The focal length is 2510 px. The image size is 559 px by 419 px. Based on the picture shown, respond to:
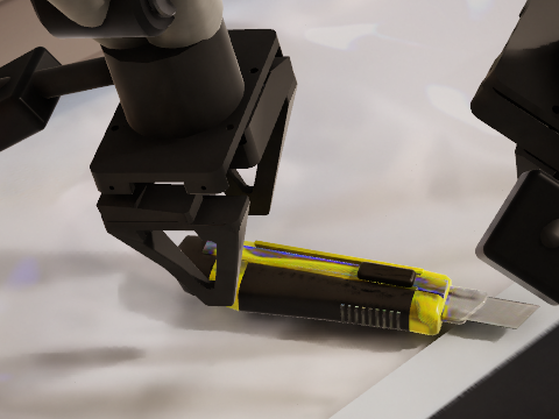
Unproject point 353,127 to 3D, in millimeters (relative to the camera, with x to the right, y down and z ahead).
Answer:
(39, -43, 1321)

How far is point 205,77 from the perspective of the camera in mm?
1121

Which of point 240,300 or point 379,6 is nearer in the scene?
point 240,300

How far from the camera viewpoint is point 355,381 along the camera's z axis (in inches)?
46.93

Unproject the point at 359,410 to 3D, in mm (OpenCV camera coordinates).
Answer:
(37, 94, 1173)

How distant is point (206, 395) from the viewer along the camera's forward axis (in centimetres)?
118.9

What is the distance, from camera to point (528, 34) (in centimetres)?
106.0

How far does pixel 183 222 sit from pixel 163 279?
0.380 ft

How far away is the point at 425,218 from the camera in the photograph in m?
1.27

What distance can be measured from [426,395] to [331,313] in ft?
0.22

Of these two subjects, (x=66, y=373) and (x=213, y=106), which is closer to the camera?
(x=213, y=106)

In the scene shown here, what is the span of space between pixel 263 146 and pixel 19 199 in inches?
7.27

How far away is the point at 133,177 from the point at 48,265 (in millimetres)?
144

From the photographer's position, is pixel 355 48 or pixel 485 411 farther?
pixel 355 48

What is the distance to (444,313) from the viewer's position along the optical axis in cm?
120.3

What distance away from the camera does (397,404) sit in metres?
1.17

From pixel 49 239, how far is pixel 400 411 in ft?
0.70

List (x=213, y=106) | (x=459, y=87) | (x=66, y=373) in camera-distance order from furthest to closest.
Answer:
(x=459, y=87)
(x=66, y=373)
(x=213, y=106)

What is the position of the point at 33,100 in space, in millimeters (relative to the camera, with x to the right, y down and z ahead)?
(-115, -51, 1165)

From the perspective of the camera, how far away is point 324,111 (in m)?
1.33

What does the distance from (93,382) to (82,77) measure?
0.15 m

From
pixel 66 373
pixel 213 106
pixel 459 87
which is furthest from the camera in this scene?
pixel 459 87

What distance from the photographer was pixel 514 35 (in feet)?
3.47
